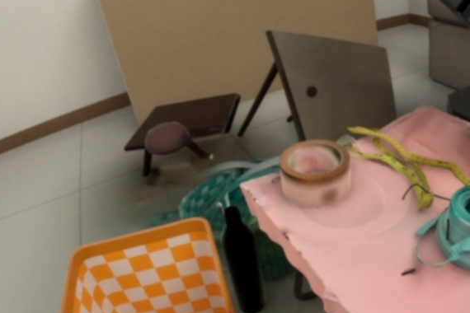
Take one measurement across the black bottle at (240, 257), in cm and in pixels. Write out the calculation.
True size ≈ 5.8 cm
Edge pixels: (225, 260), (257, 254)
Size in pixels = √((257 − 225)² + (260 − 254)²) = 33 px
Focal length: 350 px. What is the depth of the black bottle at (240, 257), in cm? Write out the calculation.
Depth = focal length × true size / size in pixels = 350 × 5.8 / 33 = 61.5 cm
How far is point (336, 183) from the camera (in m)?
0.437
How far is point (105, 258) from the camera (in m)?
0.568
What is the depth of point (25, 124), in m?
1.803
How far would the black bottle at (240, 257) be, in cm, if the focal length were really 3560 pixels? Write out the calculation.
Depth = focal length × true size / size in pixels = 3560 × 5.8 / 33 = 625.7 cm
